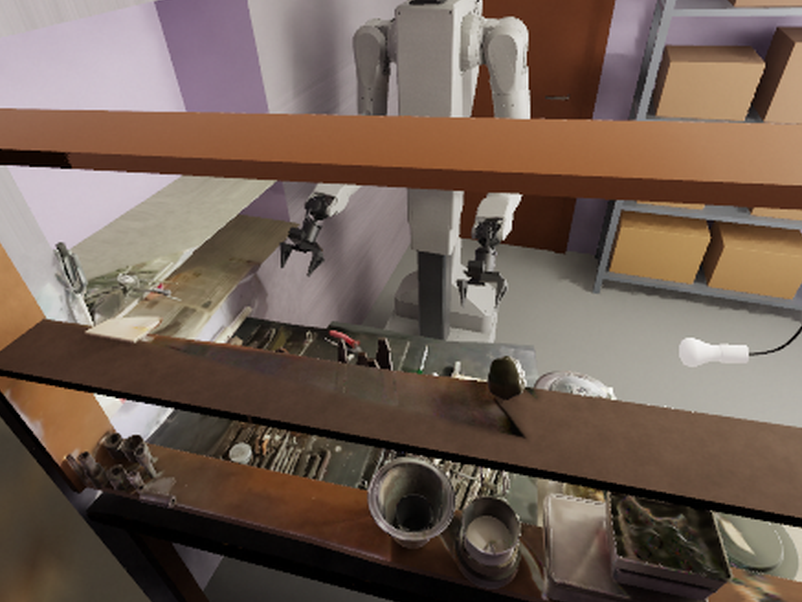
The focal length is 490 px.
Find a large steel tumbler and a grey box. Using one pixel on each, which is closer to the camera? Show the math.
Large steel tumbler: pixel (432, 476), depth: about 95.9 cm
Grey box: pixel (623, 579), depth: about 79.9 cm
Compare the depths: 79.9 < 95.9
Answer: grey box
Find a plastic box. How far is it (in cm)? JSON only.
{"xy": [566, 573], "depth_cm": 82.9}
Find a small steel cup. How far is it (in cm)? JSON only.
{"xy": [478, 505], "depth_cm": 91.4}
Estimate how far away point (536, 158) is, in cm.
43.1
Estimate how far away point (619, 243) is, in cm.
271.7
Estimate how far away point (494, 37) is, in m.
1.46
